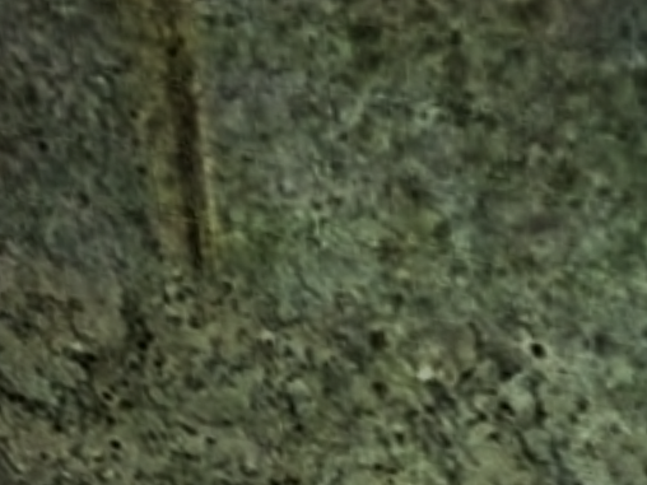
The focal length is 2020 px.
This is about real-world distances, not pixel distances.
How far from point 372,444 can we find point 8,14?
0.192m

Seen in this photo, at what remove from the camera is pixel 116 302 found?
71.7cm

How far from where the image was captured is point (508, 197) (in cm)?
63.8

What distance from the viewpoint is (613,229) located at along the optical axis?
0.629 m

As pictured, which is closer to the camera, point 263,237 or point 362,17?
point 362,17

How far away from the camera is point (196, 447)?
0.732 metres

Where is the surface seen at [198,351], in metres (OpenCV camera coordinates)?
(-0.044, 0.039, 0.713)

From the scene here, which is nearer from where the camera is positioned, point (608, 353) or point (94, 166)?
point (608, 353)

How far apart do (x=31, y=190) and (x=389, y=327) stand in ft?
0.448

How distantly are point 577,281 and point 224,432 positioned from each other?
0.153 meters

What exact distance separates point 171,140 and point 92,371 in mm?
104

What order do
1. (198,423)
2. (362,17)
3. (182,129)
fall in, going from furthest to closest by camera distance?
(198,423), (182,129), (362,17)

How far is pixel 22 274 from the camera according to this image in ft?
2.388

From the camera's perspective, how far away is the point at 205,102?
2.184ft

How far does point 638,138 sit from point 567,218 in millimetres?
37

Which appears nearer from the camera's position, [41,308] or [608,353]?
[608,353]

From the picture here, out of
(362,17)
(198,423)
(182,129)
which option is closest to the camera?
(362,17)

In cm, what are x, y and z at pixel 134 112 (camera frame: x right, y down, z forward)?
(-6.3, -4.3, 67.8)

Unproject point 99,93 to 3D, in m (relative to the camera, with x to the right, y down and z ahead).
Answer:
(-0.075, -0.050, 0.680)

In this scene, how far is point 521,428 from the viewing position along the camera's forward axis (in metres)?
0.674

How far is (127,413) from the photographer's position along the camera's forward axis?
2.419 ft

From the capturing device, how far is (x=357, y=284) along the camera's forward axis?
674mm

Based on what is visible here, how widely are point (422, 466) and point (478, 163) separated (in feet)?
0.392
